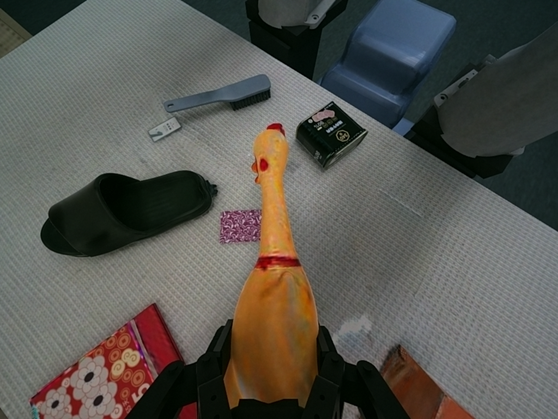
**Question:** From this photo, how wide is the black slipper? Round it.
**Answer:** 4 inches

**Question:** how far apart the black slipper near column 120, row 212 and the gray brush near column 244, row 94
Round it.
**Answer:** 13 inches

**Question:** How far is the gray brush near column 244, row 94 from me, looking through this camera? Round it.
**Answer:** 13 inches

